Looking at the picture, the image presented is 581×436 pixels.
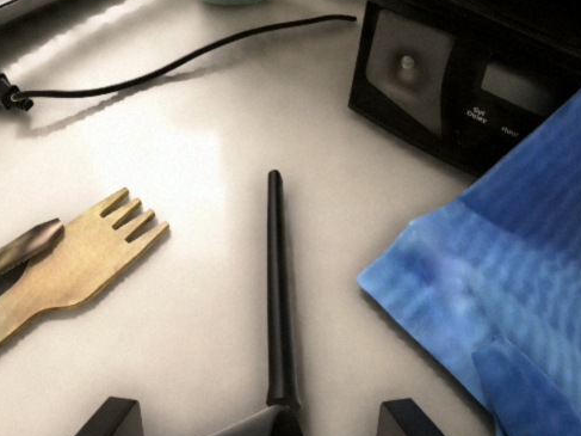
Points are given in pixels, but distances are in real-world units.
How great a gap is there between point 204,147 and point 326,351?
0.089 m

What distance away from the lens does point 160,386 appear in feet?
0.284

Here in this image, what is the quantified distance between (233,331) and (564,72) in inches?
6.00

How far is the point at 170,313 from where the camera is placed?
0.327 ft

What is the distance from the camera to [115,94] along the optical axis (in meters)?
0.166

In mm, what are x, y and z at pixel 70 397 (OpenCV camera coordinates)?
(-56, 48, 80)

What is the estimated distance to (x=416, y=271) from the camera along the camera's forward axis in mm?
108

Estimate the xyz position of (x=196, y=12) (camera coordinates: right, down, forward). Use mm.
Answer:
(-65, -146, 238)

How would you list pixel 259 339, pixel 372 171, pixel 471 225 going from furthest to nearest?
pixel 372 171 > pixel 471 225 > pixel 259 339

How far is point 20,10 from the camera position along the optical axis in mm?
204

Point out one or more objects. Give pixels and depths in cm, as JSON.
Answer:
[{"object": "wooden fork", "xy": [103, 253], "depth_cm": 10.6}, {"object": "black power cord", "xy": [8, 96], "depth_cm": 14.8}]

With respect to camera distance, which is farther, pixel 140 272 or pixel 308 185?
pixel 308 185

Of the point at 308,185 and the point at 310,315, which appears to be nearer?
the point at 310,315

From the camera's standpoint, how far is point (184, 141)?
0.478ft

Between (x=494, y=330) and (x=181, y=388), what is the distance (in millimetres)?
85

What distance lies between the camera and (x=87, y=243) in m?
0.108

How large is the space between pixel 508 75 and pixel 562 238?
0.205ft

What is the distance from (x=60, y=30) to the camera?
0.728 ft
